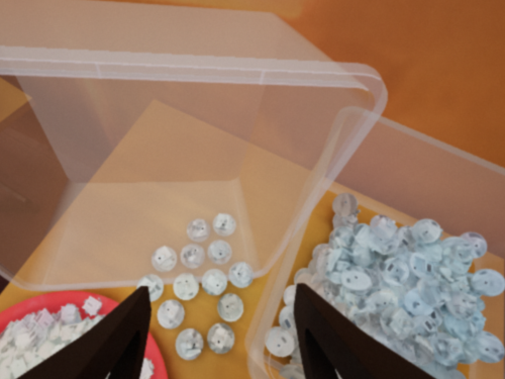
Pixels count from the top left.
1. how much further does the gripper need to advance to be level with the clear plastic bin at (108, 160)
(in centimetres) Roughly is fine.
27
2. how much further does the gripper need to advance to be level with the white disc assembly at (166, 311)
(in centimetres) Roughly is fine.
17
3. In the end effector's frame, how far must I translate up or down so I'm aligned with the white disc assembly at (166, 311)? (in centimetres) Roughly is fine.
down: 19
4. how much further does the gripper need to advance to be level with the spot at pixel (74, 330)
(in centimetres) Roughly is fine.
13
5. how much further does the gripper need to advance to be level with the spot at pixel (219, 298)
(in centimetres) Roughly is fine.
19
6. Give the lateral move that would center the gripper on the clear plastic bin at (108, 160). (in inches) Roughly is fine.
left: 6
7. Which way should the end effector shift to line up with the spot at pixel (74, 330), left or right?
left
